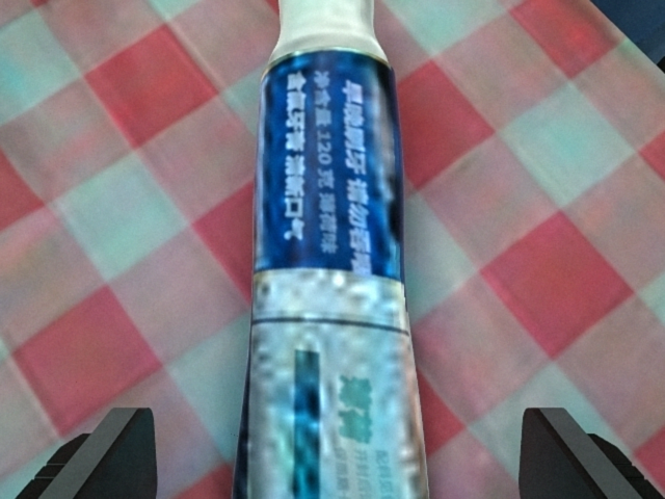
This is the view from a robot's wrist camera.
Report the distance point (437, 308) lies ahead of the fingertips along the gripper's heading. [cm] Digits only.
4.7
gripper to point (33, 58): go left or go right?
left
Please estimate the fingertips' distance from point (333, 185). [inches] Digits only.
2.3
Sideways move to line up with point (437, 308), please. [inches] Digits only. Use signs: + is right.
1.1
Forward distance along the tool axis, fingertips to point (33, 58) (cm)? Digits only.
8.3
